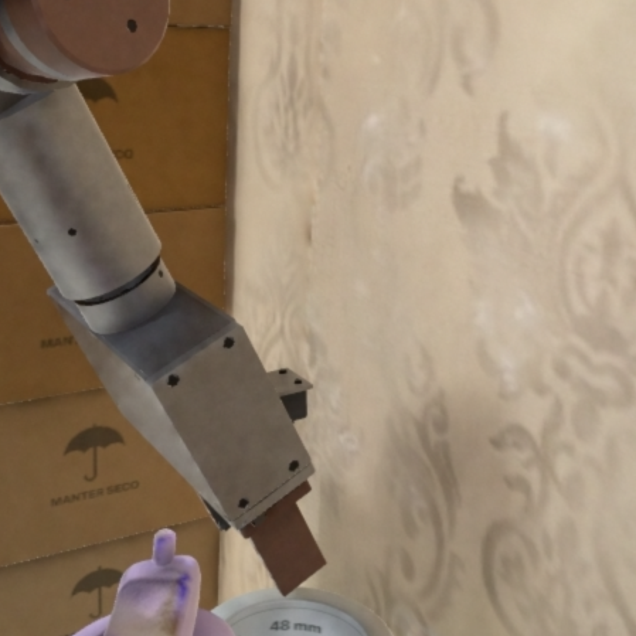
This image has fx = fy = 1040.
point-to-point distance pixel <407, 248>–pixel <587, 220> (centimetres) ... 13
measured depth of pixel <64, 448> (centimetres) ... 71
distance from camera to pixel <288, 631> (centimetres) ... 57
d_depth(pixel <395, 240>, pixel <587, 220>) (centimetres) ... 12
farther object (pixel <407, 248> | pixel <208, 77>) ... pixel <208, 77>
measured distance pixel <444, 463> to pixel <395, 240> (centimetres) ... 12
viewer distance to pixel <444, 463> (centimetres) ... 52
